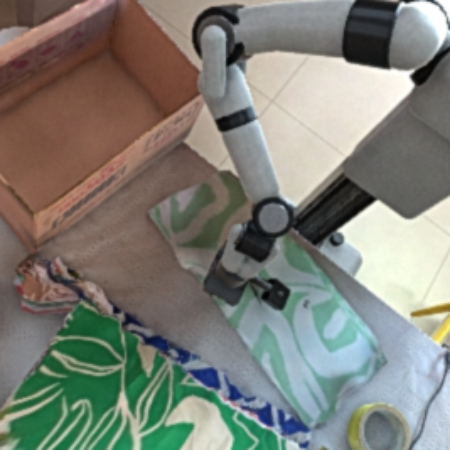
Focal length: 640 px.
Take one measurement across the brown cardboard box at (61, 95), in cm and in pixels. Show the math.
Actual span ≈ 31.9 cm
Opposite edges: (17, 37), (127, 181)
Span in the image = √((127 - 17)² + (181 - 37)²) = 181 px
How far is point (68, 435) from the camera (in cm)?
93.3
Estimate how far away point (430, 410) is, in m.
1.216
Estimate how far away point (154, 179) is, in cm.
126.4
